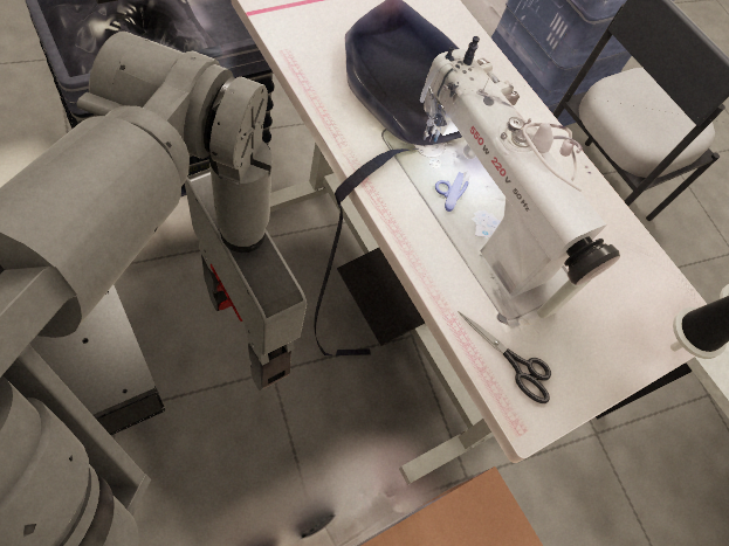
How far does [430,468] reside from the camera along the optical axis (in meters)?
1.669

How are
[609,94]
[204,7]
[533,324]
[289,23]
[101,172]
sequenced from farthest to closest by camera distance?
[609,94], [204,7], [289,23], [533,324], [101,172]

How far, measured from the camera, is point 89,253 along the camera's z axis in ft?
0.946

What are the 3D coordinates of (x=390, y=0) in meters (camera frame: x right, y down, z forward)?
(0.060, -0.632, 1.388)

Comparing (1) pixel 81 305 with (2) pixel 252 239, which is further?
(2) pixel 252 239

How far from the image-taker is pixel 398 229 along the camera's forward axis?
3.766 feet

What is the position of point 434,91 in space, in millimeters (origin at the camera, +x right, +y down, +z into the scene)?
(131, -337, 1114)

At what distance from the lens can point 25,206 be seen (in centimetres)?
27.7

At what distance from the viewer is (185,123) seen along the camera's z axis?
400mm

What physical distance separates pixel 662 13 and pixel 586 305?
36.39 inches

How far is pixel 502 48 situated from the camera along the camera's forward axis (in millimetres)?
2269

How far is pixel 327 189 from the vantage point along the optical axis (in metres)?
2.022

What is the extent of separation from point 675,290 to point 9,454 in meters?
1.223

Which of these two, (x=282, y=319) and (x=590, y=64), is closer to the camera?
(x=282, y=319)

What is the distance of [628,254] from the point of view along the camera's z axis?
121.9cm

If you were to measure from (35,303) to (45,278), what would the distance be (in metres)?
0.012

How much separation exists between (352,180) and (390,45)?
0.407 m
